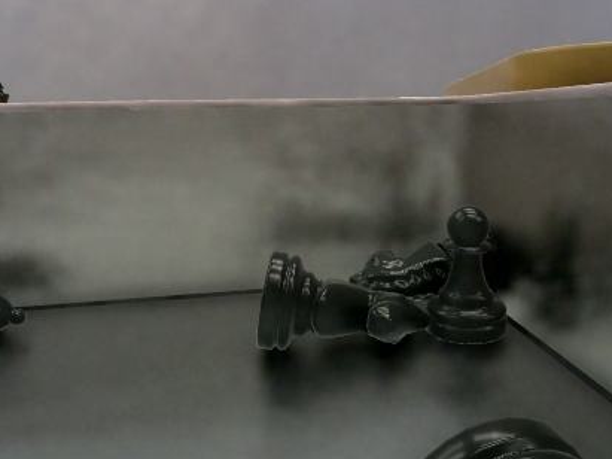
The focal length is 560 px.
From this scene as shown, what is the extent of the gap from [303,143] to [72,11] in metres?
0.604

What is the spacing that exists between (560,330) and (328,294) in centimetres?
4.1

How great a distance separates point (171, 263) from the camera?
0.135m

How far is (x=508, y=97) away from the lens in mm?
105

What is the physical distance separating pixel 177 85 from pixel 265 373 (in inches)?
23.11

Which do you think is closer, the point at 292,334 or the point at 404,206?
the point at 292,334

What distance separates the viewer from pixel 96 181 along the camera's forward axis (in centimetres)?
13.0

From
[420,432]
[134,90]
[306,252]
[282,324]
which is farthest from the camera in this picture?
[134,90]

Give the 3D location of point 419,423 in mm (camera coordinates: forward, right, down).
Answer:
(77, 16, 27)

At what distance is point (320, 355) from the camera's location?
0.330ft

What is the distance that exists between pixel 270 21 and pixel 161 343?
559 mm

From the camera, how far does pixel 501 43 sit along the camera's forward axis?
58.0 centimetres

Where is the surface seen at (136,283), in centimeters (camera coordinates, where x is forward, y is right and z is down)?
(13.5, -3.9, 1.3)

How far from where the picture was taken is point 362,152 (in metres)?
0.134

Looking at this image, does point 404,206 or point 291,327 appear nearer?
point 291,327

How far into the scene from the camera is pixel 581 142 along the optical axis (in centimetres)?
8.5

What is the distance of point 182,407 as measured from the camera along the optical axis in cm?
8.5
